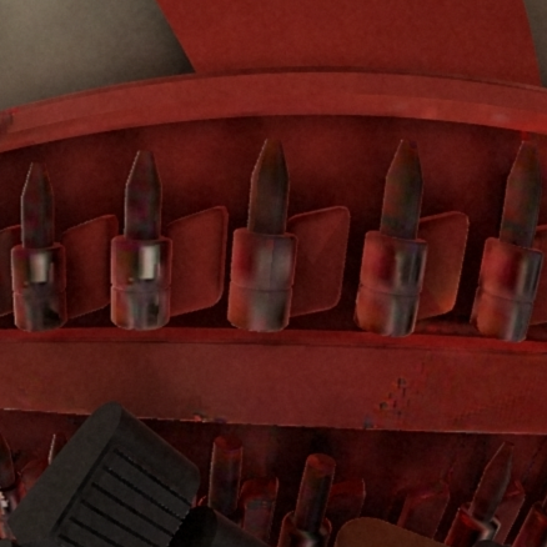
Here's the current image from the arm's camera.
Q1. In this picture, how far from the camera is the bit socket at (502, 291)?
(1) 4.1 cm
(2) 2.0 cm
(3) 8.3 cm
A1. 3

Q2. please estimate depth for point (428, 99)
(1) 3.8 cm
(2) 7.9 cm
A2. 2

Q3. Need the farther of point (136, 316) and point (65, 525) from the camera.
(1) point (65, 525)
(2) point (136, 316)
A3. 2

